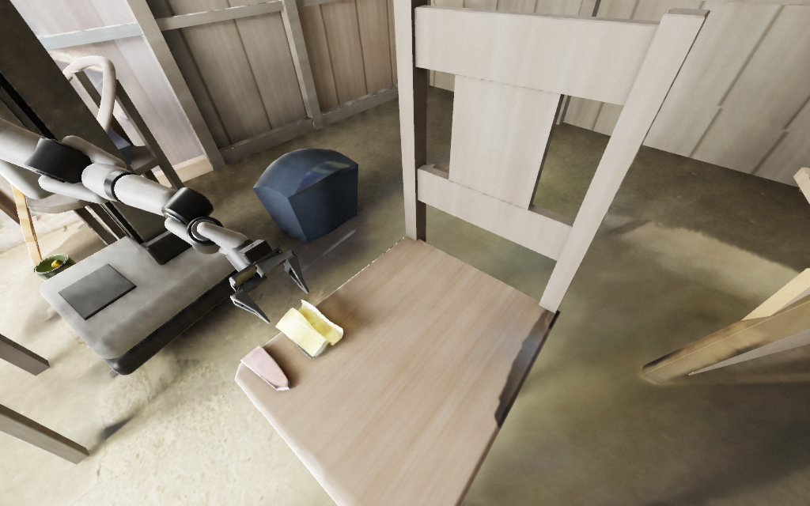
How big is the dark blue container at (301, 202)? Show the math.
Physical size ≈ 43.8 cm
Edges: (271, 217), (354, 162)
Apparent size = √((354 − 271)² + (217 − 162)²) = 100 px
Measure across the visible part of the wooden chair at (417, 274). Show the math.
Physical size ≈ 66.4 cm
Edges: (316, 479), (548, 13)
Apparent size = √((548 − 316)² + (479 − 13)²) = 521 px
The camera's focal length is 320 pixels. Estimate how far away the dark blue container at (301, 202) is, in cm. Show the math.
Depth = focal length × physical size ÷ apparent size = 320 × 43.8 ÷ 100 = 140.2 cm
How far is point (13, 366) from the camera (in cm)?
105.8
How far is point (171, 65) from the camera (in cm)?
157.1
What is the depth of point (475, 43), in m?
0.423
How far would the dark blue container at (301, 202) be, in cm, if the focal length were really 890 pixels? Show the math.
Depth = focal length × physical size ÷ apparent size = 890 × 43.8 ÷ 100 = 389.8 cm
